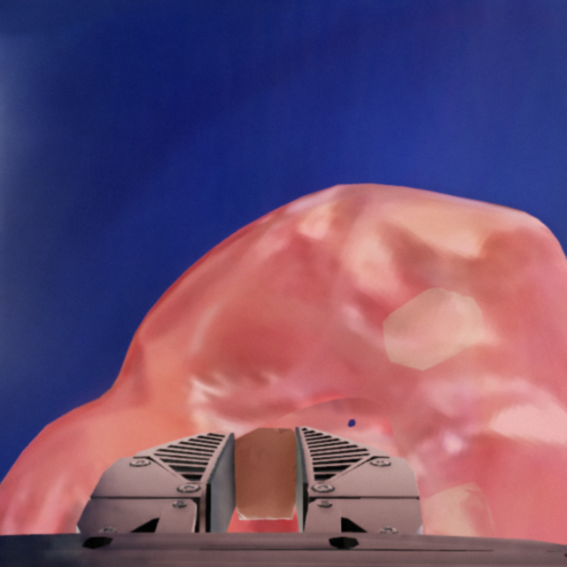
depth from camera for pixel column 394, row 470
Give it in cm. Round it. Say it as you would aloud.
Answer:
thirteen centimetres
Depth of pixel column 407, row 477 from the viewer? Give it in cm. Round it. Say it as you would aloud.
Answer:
twelve centimetres
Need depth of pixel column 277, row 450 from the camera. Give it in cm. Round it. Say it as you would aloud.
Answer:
seventeen centimetres
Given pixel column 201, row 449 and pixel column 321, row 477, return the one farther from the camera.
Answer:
pixel column 201, row 449
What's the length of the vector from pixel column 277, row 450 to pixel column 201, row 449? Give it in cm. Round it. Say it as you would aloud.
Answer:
three centimetres
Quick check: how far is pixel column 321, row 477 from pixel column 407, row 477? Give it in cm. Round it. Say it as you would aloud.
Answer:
two centimetres
